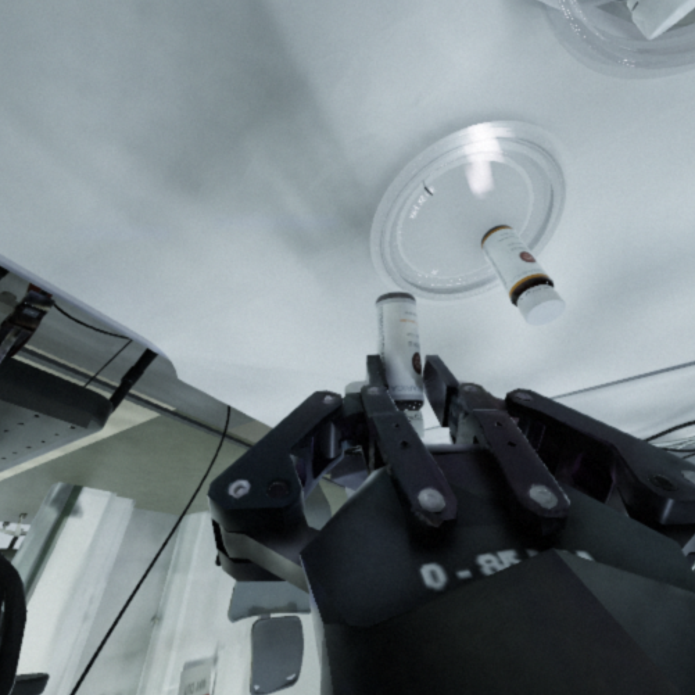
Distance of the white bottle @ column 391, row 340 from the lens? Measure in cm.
Approximately 16.3 centimeters
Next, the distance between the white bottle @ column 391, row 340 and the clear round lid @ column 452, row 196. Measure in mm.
Approximately 111 millimeters
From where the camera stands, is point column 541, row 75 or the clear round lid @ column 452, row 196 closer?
Point column 541, row 75
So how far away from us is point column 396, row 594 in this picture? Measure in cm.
Approximately 5.8 centimeters
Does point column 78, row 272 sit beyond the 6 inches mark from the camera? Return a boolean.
True
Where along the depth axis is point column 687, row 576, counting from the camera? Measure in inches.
Approximately 2.5 inches
